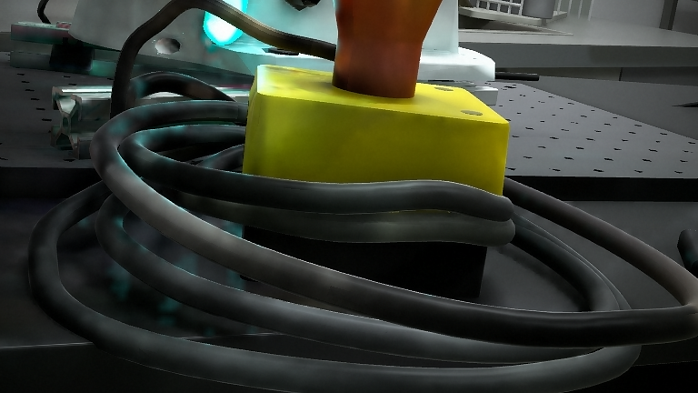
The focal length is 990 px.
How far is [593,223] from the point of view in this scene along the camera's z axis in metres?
0.346

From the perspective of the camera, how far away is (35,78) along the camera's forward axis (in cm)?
55.7

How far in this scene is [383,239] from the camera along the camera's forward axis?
0.276 meters

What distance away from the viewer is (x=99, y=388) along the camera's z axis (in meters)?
0.257

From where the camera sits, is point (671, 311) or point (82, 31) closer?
point (671, 311)

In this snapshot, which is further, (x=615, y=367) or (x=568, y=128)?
(x=568, y=128)

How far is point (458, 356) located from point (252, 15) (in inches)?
9.76

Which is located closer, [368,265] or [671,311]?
[671,311]

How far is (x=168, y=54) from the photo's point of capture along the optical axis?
45.6 centimetres

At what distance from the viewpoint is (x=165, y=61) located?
0.599 metres

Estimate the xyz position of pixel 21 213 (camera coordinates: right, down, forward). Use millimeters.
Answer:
(-117, 6, 352)

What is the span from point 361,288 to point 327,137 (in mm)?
76

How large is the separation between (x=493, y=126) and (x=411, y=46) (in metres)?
0.039

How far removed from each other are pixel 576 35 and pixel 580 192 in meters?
1.450

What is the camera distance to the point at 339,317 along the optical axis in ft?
0.847

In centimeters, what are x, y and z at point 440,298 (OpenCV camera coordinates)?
(2.1, 2.4, 23.2)

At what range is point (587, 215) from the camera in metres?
0.351
